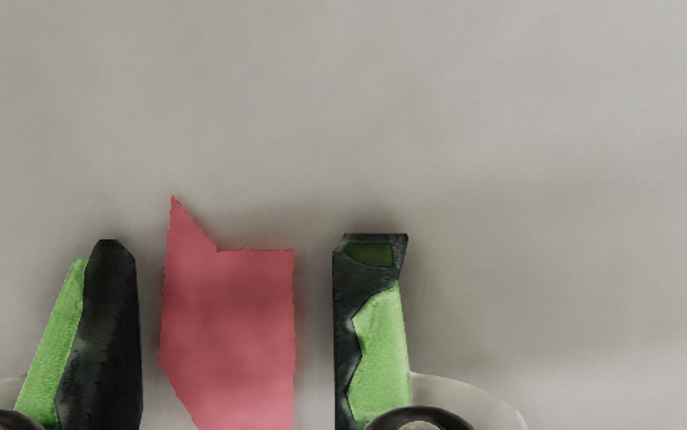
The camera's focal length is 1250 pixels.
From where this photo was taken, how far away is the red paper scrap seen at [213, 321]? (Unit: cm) 16.1
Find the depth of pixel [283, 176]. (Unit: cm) 15.4
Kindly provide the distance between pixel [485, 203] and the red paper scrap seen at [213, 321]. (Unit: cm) 3.8
